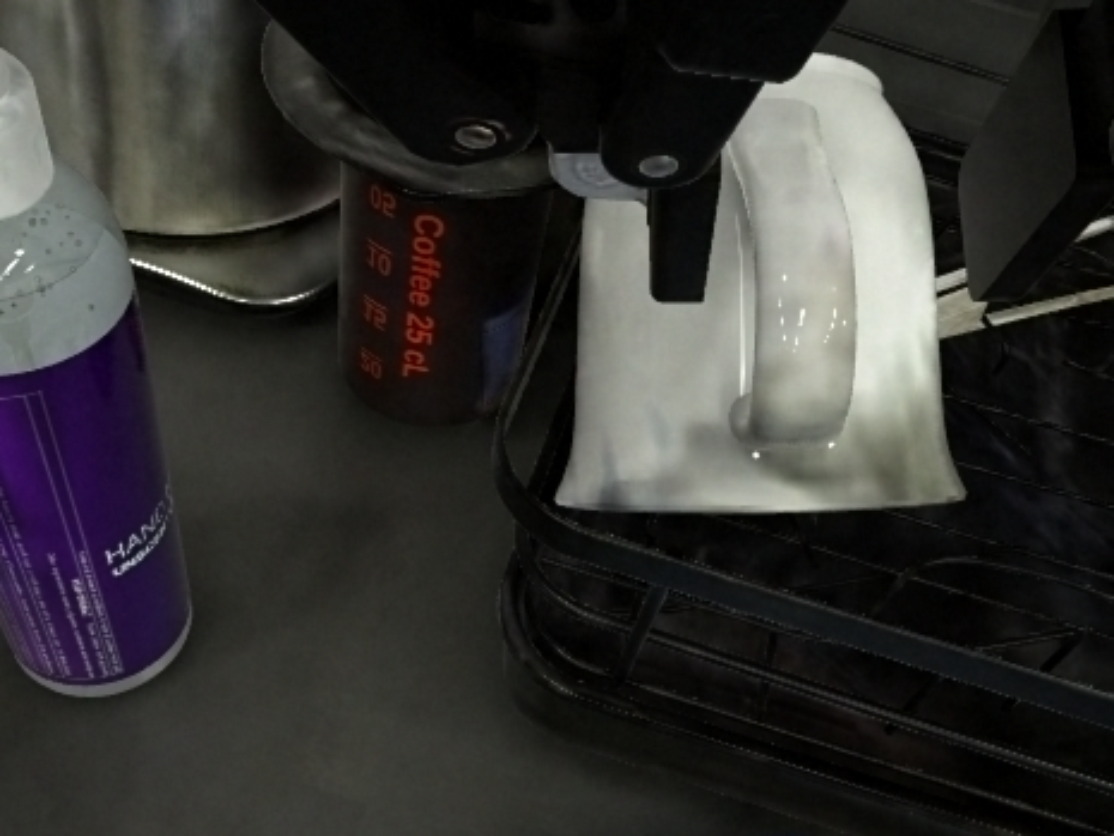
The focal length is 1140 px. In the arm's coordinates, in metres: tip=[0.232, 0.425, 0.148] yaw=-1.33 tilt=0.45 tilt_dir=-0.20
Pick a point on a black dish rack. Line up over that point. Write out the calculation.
Black dish rack: pixel (530, 509)
Going straight down, the gripper lands at: (617, 708)
Offset right in the picture ≈ -0.032 m
Offset up in the picture ≈ 0.003 m
Picture right, in the arm's axes = (cos(yaw), sin(yaw)) = (cos(-1.33), sin(-1.33)) = (0.238, -0.971)
Picture up, in the arm's axes = (-sin(yaw), cos(yaw)) = (0.971, 0.238)
Move = offset right * picture right + offset up * picture up = -0.032 * (0.238, -0.971) + 0.003 * (0.971, 0.238) = (-0.005, 0.032) m
Target = tip + move = (0.232, 0.425) + (-0.005, 0.032) = (0.227, 0.457) m
Length of the move = sqrt((-0.005)^2 + 0.032^2) = 0.032 m
Lined up already (within 0.02 m)? 0.032 >= 0.02, so no
